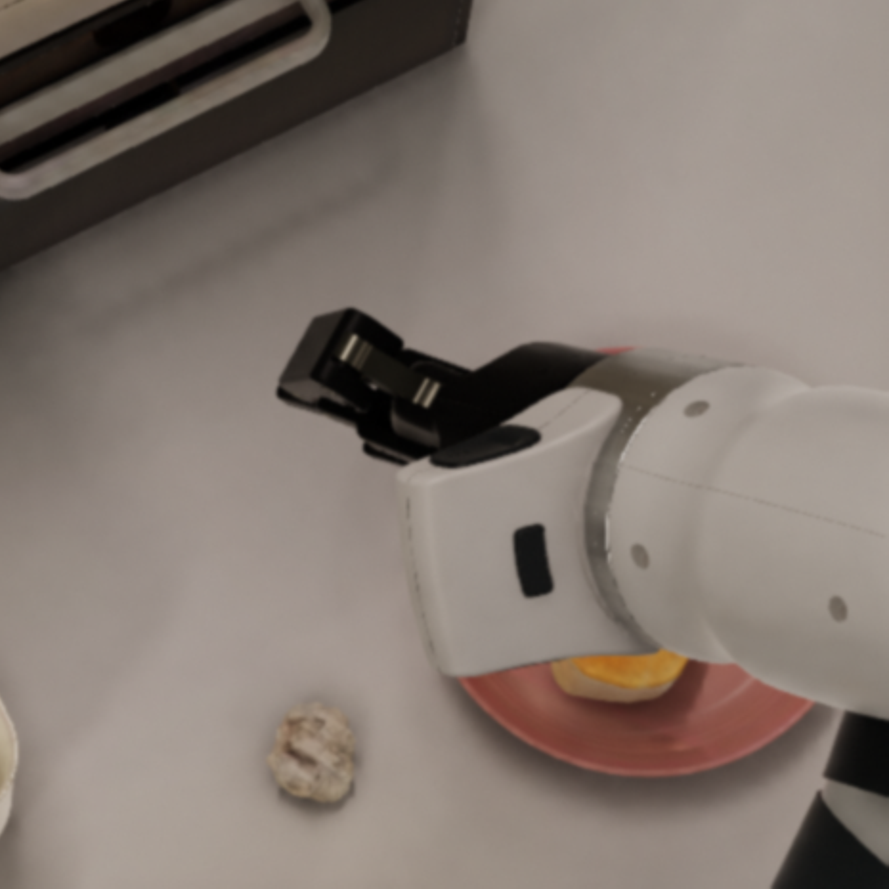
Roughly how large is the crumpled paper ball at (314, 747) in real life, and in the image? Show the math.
True span ≈ 4.0 cm
Edges: (301, 797), (326, 707)
Span in the image = √((326 − 301)² + (797 − 707)²) = 93 px
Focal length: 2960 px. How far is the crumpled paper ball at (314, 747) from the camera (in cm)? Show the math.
Distance from the camera = focal length × true span / span in the image = 2960 × 4.0 / 93 = 127.3 cm
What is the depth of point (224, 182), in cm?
140.4
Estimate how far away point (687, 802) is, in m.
1.307
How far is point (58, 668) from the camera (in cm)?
133.2
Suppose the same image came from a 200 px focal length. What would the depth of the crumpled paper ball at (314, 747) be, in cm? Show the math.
Distance from the camera = focal length × true span / span in the image = 200 × 4.0 / 93 = 8.6 cm
